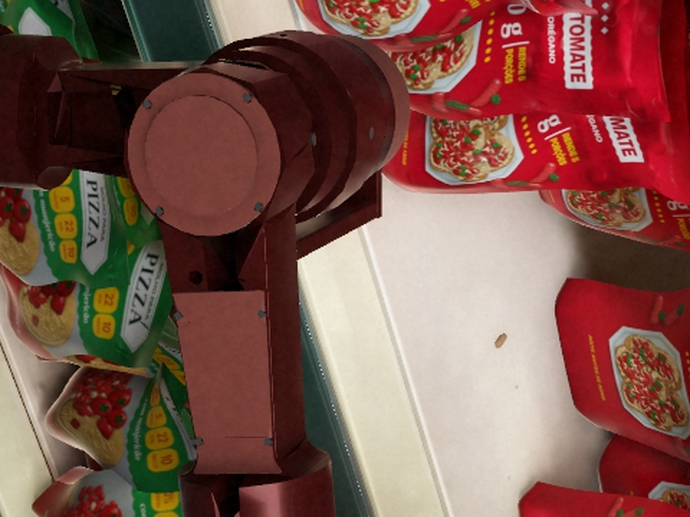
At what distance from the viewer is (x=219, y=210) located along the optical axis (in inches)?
28.54

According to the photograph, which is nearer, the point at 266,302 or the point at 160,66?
the point at 266,302

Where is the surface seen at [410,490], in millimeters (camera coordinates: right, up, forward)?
(36, -128, 1085)

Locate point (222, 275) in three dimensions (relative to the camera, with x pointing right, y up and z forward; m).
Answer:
(-0.047, -0.006, 0.749)

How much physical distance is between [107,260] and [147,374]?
135mm

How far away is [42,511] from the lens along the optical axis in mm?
1367

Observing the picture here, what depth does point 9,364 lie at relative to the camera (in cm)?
136.2

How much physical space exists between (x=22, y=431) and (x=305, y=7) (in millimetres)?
507

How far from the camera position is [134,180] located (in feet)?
2.416

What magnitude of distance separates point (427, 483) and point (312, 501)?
35.3cm

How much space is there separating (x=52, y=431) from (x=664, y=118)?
1.959ft

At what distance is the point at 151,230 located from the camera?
1.233 m

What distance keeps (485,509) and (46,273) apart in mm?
333

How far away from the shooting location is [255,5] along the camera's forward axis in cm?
97.7

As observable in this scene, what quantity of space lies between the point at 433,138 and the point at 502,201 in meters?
0.107

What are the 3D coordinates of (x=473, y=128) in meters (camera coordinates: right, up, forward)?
(0.066, 0.066, 0.999)

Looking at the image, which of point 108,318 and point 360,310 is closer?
point 360,310

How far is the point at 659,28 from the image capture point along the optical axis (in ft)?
2.981

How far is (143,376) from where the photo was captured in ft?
4.390

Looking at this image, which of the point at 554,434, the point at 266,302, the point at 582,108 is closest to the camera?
the point at 266,302

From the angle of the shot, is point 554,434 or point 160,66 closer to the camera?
point 160,66

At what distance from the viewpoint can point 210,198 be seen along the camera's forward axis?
0.725 meters

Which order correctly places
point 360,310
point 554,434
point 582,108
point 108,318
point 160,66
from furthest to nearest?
point 108,318 > point 554,434 > point 360,310 > point 582,108 > point 160,66
